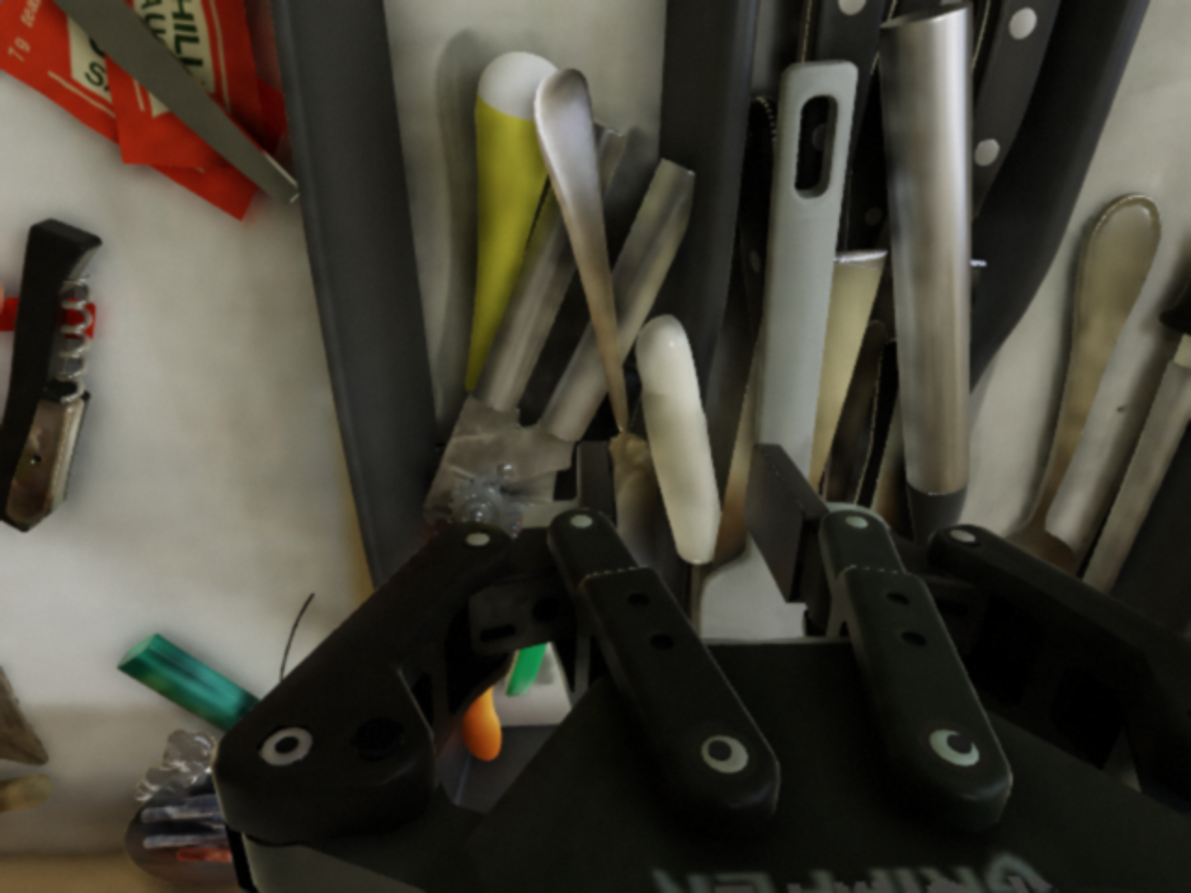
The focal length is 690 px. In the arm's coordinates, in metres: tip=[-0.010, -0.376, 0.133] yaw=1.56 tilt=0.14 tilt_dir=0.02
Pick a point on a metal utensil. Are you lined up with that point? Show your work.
Metal utensil: at (1128, 233)
Spot straight below the gripper: (642, 351)
Error right in the picture ≈ 0.168 m
Error up in the picture ≈ 0.042 m
Picture right, in the arm's axes = (cos(yaw), sin(yaw)) = (cos(1.56), sin(1.56)) = (0.011, 1.000)
Picture up, in the arm's axes = (-sin(yaw), cos(yaw)) = (-1.000, 0.011)
Move = error right · picture right + error up · picture up = 0.168 · (0.011, 1.000) + 0.042 · (-1.000, 0.011) = (-0.040, 0.168) m
New position = tip + move = (-0.010, -0.376) + (-0.040, 0.168) = (-0.050, -0.208) m
Distance to move = √((-0.040)² + 0.168²) = 0.173 m
Lined up (within 0.02 m)? 0.173 ≥ 0.02, so no
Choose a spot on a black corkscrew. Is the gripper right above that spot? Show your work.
Black corkscrew: at (43, 484)
Spot straight below the gripper: (642, 351)
Error right in the picture ≈ -0.221 m
Error up in the picture ≈ -0.061 m
Picture right, in the arm's axes = (cos(yaw), sin(yaw)) = (cos(1.56), sin(1.56)) = (0.011, 1.000)
Picture up, in the arm's axes = (-sin(yaw), cos(yaw)) = (-1.000, 0.011)
Move = error right · picture right + error up · picture up = -0.221 · (0.011, 1.000) + (-0.061) · (-1.000, 0.011) = (0.059, -0.222) m
New position = tip + move = (-0.010, -0.376) + (0.059, -0.222) = (0.049, -0.598) m
Distance to move = √(0.059² + (-0.222)²) = 0.230 m
Lined up (within 0.02 m)? 0.230 ≥ 0.02, so no
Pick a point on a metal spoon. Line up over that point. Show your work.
Metal spoon: at (555, 121)
Spot straight below the gripper: (642, 351)
Error right in the picture ≈ -0.031 m
Error up in the picture ≈ 0.074 m
Picture right, in the arm's axes = (cos(yaw), sin(yaw)) = (cos(1.56), sin(1.56)) = (0.011, 1.000)
Picture up, in the arm's axes = (-sin(yaw), cos(yaw)) = (-1.000, 0.011)
Move = error right · picture right + error up · picture up = -0.031 · (0.011, 1.000) + 0.074 · (-1.000, 0.011) = (-0.074, -0.030) m
New position = tip + move = (-0.010, -0.376) + (-0.074, -0.030) = (-0.084, -0.406) m
Distance to move = √((-0.074)² + (-0.030)²) = 0.080 m
Lined up before moving (within 0.02 m)? 0.080 ≥ 0.02, so no
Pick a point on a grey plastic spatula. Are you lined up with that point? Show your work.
Grey plastic spatula: at (791, 309)
Spot straight below the gripper: (642, 351)
Error right in the picture ≈ 0.043 m
Error up in the picture ≈ 0.023 m
Picture right, in the arm's axes = (cos(yaw), sin(yaw)) = (cos(1.56), sin(1.56)) = (0.011, 1.000)
Picture up, in the arm's axes = (-sin(yaw), cos(yaw)) = (-1.000, 0.011)
Move = error right · picture right + error up · picture up = 0.043 · (0.011, 1.000) + 0.023 · (-1.000, 0.011) = (-0.023, 0.043) m
New position = tip + move = (-0.010, -0.376) + (-0.023, 0.043) = (-0.033, -0.333) m
Distance to move = √((-0.023)² + 0.043²) = 0.049 m
Lined up (within 0.02 m)? 0.049 ≥ 0.02, so no
